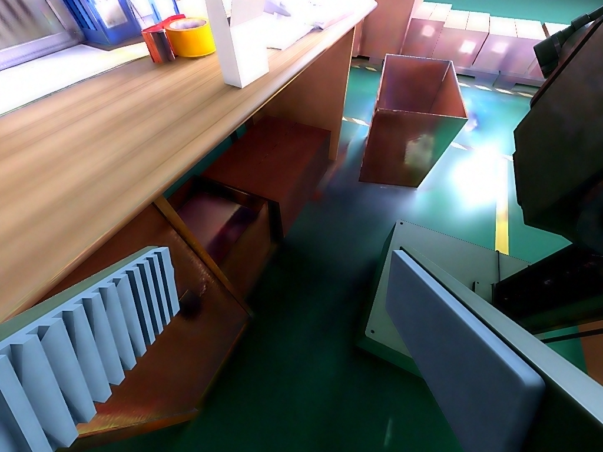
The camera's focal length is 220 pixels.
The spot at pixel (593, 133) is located 0.436 m from the end effector's fingertips.
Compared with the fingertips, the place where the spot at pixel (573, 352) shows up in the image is lower.
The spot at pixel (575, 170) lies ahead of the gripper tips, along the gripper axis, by 0.221 m.
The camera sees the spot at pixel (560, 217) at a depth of 0.305 m.
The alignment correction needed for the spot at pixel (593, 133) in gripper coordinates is 0.365 m to the right and 0.069 m up.
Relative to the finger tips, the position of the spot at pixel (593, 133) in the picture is higher.
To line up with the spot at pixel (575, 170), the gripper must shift right.
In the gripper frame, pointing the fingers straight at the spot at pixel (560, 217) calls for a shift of 0.359 m to the right and 0.037 m down.
